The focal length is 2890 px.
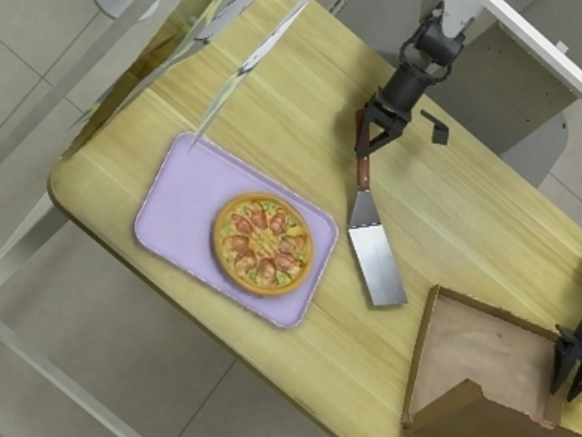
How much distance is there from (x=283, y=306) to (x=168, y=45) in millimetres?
454

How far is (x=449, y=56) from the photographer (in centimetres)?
450.5

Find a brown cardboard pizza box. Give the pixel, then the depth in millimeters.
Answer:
[440, 419], 4400 millimeters

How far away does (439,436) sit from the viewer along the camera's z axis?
446.1cm

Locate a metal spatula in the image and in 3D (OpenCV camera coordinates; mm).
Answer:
(361, 220), at (112, 4, 4595)

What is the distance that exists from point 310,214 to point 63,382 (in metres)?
0.619

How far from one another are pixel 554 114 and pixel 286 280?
1.792 feet

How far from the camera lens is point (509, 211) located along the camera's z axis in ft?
15.568

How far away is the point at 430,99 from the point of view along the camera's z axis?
15.599 ft

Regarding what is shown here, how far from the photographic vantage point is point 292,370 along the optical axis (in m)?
4.471

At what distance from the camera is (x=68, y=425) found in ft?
16.737

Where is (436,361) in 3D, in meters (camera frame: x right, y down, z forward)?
(0.229, 0.226, 4.581)

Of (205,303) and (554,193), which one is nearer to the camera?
(205,303)

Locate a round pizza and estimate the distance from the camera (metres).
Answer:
(282, 258), 4.509 metres

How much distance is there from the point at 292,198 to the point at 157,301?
75.4 centimetres

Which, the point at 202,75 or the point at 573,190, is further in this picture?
the point at 573,190

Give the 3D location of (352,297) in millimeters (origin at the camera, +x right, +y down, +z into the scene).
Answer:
(97, 124, 4562)

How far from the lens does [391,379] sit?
454.1 cm

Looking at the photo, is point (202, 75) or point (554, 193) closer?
point (202, 75)

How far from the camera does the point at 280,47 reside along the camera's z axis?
466.5 centimetres
